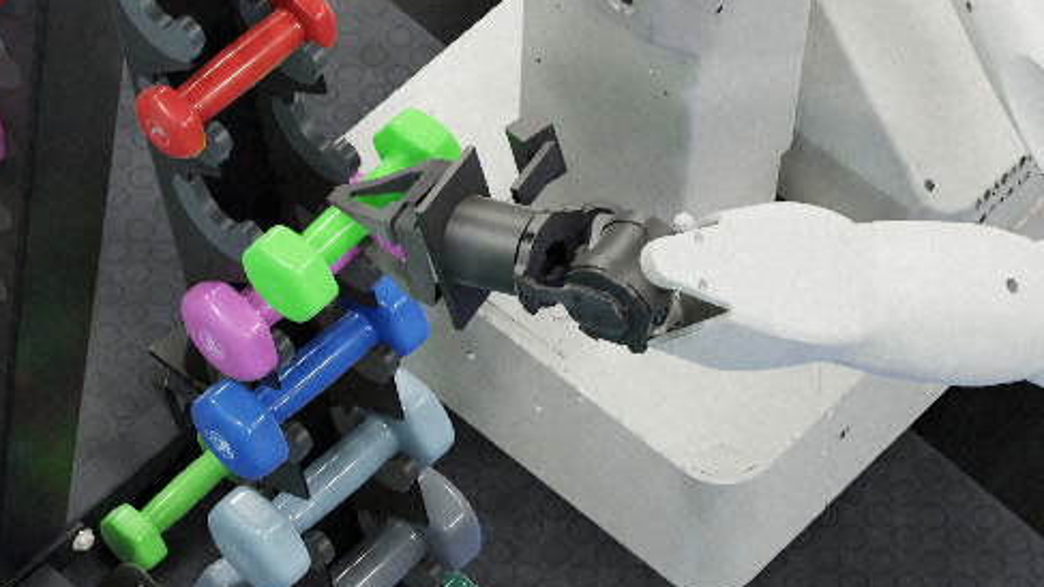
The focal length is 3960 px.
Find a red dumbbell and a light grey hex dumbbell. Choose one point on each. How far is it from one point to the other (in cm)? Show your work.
Red dumbbell: pixel (314, 18), depth: about 256.1 cm
Light grey hex dumbbell: pixel (260, 525), depth: about 279.6 cm
Difference across the image: about 35.2 cm
Depth difference = 279.6 - 256.1 = 23.5 cm
Distance = sqrt(difference across the image^2 + depth difference^2) = sqrt(35.2^2 + 23.5^2) = 42.3 cm
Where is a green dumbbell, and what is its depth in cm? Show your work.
Pixel: (284, 260)
Edge pixels: (263, 299), (347, 216)
Size in the image = sqrt((347 - 263)^2 + (299 - 216)^2) = 118 px
Physical size: about 7.6 cm
Depth = focal length * physical size / size in the image = 3960 * 7.6 / 118 = 255.1 cm
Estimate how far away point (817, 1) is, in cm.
334.3
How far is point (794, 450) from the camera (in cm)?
335.4
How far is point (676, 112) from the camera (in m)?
3.194
